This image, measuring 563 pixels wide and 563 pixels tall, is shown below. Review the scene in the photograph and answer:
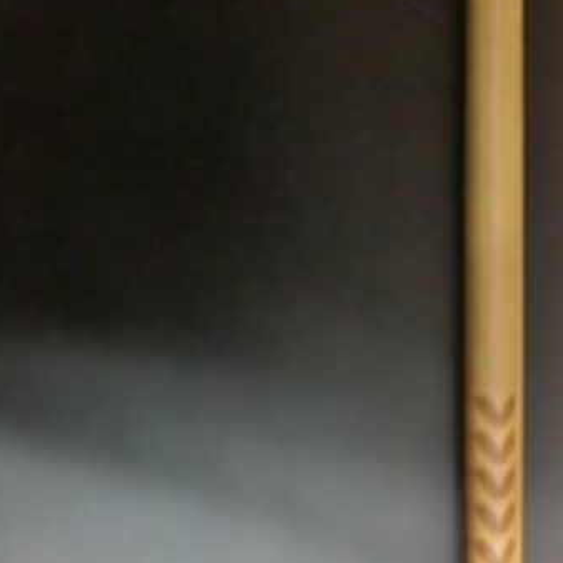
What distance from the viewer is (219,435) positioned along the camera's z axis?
0.171 metres

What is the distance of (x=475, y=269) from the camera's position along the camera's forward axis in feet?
0.541

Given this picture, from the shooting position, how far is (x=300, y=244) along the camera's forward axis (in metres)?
0.171

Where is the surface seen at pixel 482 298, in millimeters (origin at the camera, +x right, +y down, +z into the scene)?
(28, 2, 164)

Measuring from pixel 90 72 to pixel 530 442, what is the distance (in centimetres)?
8.3

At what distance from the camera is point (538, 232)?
17.2cm

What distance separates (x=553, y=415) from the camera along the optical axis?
173mm

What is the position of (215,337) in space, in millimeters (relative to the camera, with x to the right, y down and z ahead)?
(-10, 8, 171)

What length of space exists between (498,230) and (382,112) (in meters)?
0.024

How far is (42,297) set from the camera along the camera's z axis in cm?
17.0

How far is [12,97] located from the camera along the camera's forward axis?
16.8 centimetres

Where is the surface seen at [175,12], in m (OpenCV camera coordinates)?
(-0.015, -0.039, 0.168)

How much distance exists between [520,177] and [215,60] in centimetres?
4.6

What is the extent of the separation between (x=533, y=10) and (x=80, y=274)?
0.076m

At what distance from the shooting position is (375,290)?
0.171m

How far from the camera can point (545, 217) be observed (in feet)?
0.563

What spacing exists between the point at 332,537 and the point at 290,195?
5.0 cm

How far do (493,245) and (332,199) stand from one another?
0.079ft
